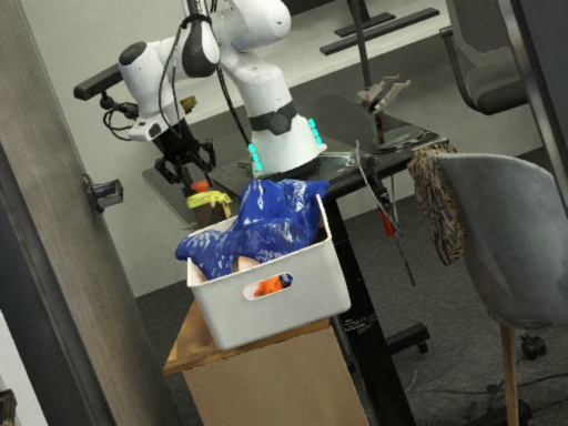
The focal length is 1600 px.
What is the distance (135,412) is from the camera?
121.36 inches

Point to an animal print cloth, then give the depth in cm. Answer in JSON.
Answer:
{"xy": [448, 232], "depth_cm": 338.0}

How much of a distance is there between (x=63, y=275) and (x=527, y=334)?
1.888 metres

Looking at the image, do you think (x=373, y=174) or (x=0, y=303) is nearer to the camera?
(x=0, y=303)

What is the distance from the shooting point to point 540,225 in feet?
10.744

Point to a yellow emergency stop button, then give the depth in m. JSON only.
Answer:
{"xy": [208, 214], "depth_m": 3.497}

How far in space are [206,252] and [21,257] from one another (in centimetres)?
65.9

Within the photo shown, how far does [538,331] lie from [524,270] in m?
1.263

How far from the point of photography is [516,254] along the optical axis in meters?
3.335

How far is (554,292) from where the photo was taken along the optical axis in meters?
3.333

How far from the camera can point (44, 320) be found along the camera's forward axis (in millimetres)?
2665

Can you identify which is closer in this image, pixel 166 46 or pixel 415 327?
pixel 166 46

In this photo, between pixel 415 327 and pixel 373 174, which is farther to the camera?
pixel 415 327

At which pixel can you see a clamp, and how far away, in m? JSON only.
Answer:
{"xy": [381, 193], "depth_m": 3.578}

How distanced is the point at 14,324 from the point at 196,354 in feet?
1.890

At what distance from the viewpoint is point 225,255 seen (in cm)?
322.3

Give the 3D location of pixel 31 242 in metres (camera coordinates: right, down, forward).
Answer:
(-0.427, 0.050, 2.717)

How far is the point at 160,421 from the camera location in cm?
338.9

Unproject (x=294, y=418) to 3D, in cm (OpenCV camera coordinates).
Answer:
(2.1, 40.5, 315.6)

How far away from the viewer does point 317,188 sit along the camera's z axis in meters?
3.371

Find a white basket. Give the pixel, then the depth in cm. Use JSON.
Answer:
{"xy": [322, 271], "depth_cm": 306.4}

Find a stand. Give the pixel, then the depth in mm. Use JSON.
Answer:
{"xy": [386, 143], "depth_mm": 3791}
